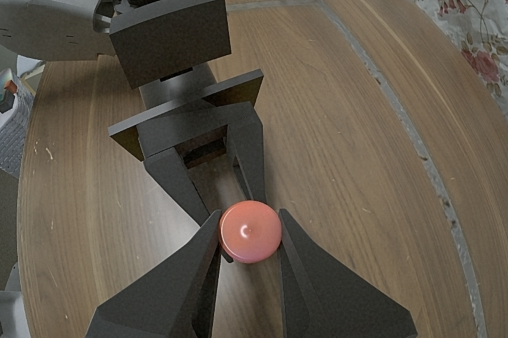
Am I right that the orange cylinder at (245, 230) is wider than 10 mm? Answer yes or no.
yes
